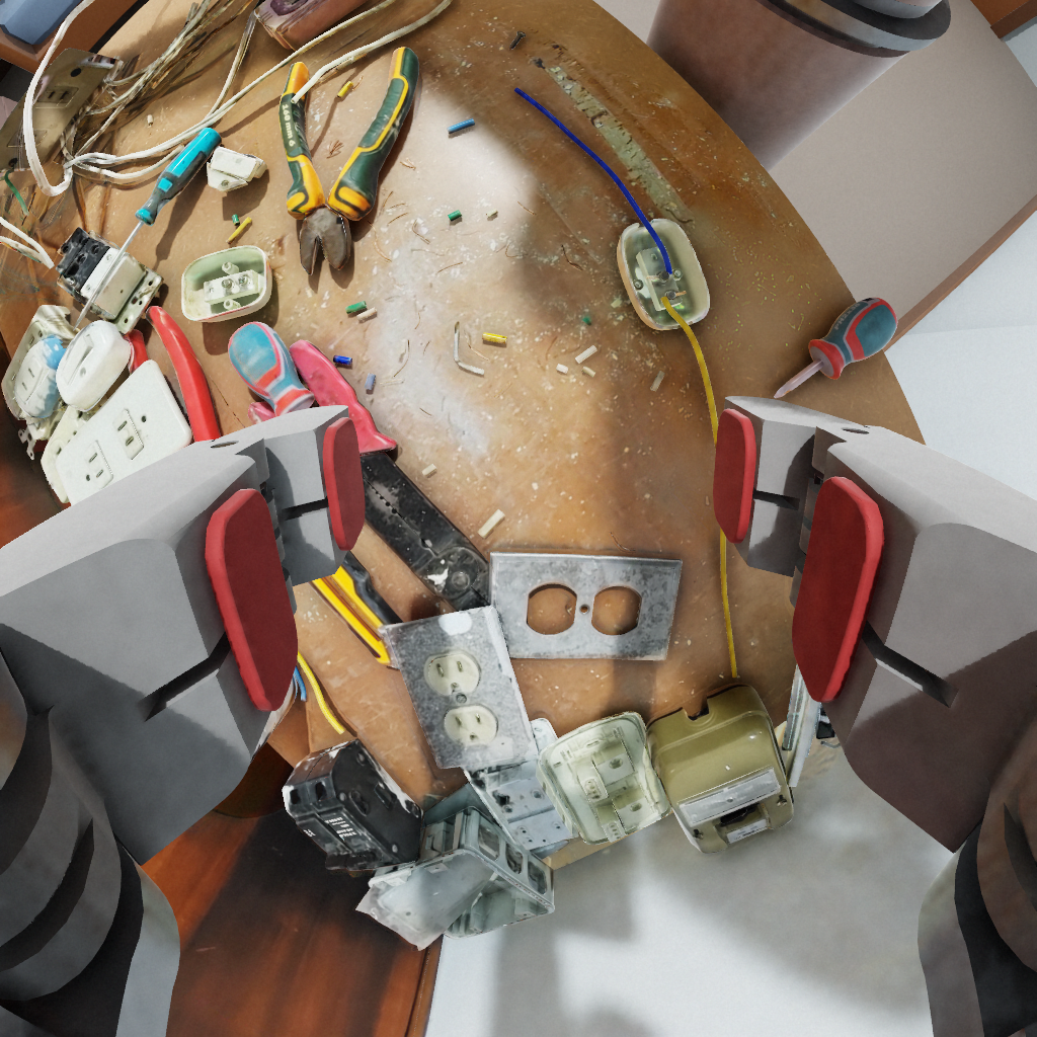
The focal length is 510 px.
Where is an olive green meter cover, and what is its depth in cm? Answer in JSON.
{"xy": [708, 753], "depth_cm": 27.4}
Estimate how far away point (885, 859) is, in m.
0.22
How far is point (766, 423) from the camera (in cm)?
9.7
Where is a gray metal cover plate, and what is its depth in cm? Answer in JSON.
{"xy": [586, 637], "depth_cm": 30.8}
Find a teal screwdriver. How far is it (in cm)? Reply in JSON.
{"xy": [178, 173], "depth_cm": 22.4}
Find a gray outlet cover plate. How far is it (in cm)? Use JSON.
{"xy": [449, 687], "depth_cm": 29.8}
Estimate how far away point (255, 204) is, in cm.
25.4
